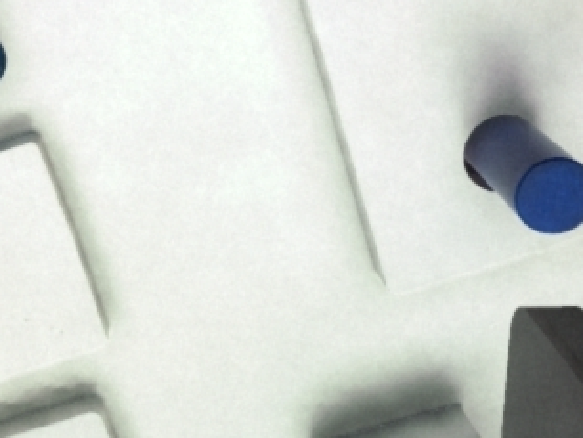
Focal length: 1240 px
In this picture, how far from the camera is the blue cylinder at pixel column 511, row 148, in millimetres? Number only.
252
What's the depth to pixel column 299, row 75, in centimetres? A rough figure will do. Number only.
28
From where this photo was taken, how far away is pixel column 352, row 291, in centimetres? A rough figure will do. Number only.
29
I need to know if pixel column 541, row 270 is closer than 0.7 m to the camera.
Yep
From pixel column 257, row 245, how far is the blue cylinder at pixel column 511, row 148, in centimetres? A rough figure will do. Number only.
7
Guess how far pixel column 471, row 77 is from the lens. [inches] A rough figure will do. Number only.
11
